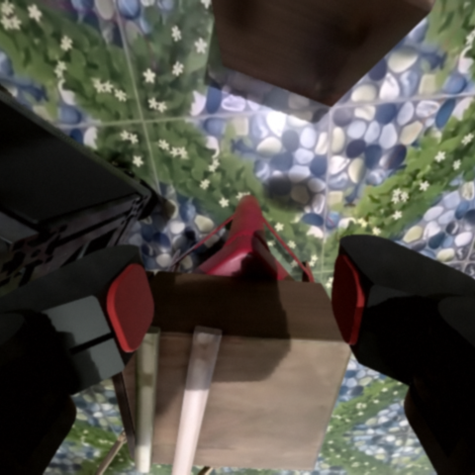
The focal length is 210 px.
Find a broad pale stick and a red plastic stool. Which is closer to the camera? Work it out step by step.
Broad pale stick: pixel (201, 345), depth: about 18.3 cm
Red plastic stool: pixel (237, 249), depth: about 27.9 cm
Compare the depths: 18.3 < 27.9
Closer to the camera: broad pale stick
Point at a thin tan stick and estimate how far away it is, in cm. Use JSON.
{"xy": [150, 340], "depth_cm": 17.8}
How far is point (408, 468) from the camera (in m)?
0.97
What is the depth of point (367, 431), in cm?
86.3
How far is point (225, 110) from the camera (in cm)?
44.0
